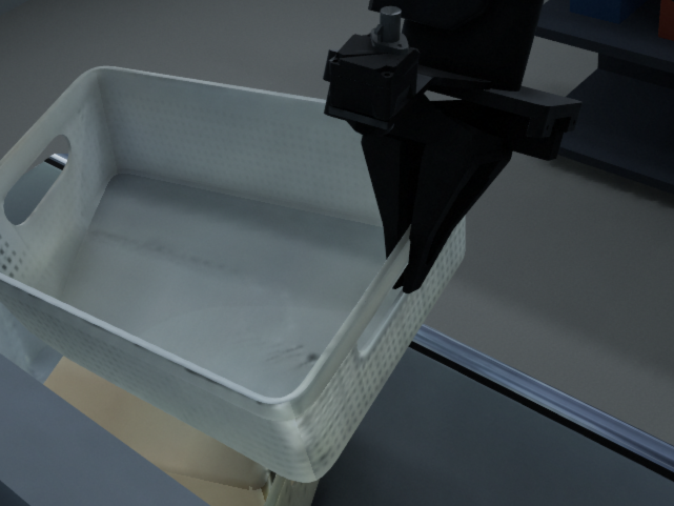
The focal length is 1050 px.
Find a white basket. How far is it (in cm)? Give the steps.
Pixel: (278, 254)
Endpoints: (112, 383), (294, 94)
Apparent size = √((294 - 112)² + (383 - 94)²) = 342 px
Real size ≈ 18.5 cm
Depth = focal length × real size / apparent size = 1050 × 18.5 / 342 = 56.8 cm
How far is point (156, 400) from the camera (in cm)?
51.4
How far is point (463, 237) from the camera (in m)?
0.55
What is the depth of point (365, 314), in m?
0.45
